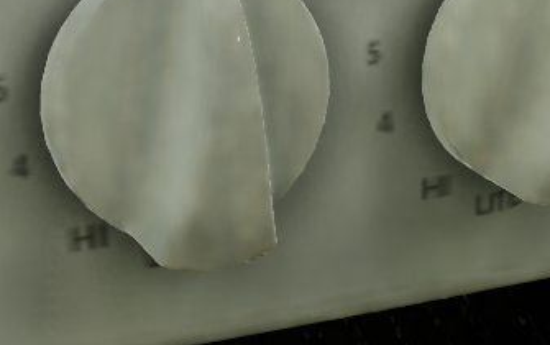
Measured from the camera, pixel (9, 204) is 19.0 cm away.
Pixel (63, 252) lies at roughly 19.7 cm from the camera.
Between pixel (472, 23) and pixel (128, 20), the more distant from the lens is pixel (472, 23).
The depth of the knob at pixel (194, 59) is 16.5 cm.
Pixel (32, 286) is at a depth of 19.8 cm.
